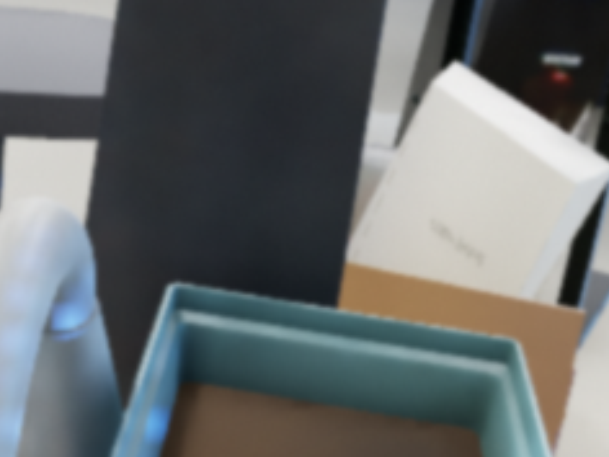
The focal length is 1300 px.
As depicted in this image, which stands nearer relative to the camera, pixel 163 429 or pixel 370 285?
pixel 163 429

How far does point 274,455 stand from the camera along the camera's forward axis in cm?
32.2

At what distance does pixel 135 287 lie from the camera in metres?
0.391

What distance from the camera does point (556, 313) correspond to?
1214mm

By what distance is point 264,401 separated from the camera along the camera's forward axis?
348 mm

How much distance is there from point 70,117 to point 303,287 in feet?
3.769

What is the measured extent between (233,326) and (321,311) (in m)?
0.024

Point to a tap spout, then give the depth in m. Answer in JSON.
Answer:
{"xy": [1, 447], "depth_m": 0.223}

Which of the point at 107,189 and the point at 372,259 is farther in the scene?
the point at 372,259

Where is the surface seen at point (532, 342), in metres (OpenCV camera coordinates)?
(0.213, 0.107, 1.228)

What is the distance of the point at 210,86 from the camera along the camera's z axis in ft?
1.213

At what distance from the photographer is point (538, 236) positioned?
1273 millimetres

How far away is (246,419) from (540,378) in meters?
0.936

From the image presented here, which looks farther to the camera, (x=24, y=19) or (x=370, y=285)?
(x=24, y=19)

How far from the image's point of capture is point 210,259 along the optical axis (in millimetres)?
388

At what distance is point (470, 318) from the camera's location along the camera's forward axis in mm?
1233

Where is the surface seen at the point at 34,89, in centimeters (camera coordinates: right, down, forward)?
(-31.2, -16.1, 148.9)

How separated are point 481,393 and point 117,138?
0.415 feet
